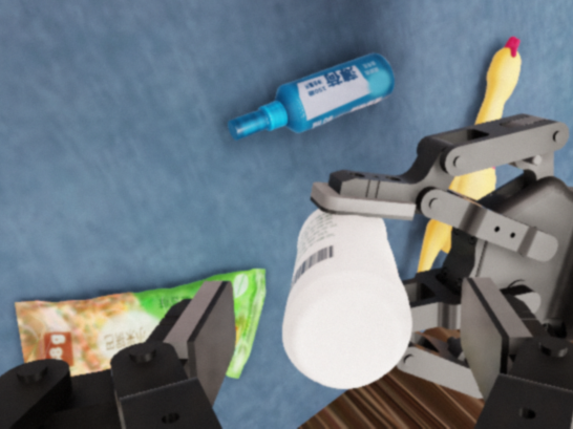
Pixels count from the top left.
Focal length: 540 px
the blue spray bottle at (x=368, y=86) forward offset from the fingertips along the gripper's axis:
35.9 cm.
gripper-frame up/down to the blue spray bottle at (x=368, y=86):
5.1 cm up.
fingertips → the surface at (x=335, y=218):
5.3 cm.
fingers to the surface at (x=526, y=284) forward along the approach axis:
8.8 cm.
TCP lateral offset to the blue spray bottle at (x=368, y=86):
2.1 cm to the right.
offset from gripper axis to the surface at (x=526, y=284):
8.1 cm to the right; 2.9 cm down.
